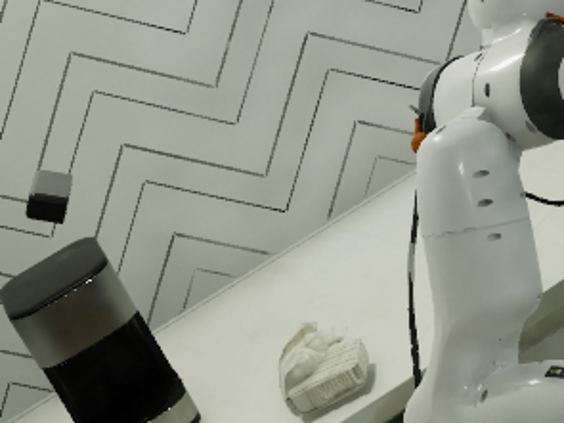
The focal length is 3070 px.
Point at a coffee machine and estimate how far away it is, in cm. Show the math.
Location: (85, 366)
Endpoints: (51, 385), (147, 327)
Apparent size = √((147 - 51)² + (385 - 327)²) = 112 px
Physical size ≈ 14.0 cm
Distance = focal length · physical size / apparent size = 3070 · 14.0 / 112 = 383.8 cm
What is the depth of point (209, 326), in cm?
422.0
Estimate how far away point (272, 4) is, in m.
4.286
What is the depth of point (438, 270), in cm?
303.9
